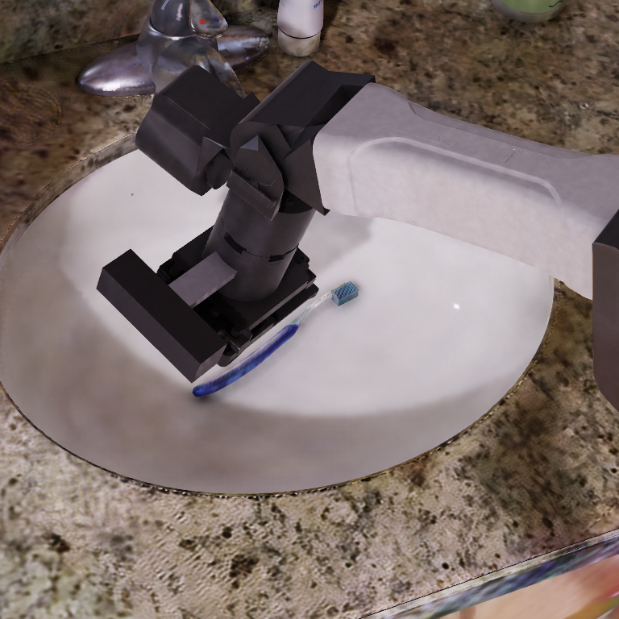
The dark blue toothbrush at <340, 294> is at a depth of 45.1 in.
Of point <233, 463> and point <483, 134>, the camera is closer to point <483, 134>.
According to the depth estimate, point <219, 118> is 32.9 in from the camera.
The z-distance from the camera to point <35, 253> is 42.6 in.
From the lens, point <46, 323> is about 42.5 in away.
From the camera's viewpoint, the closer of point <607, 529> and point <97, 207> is point <607, 529>.
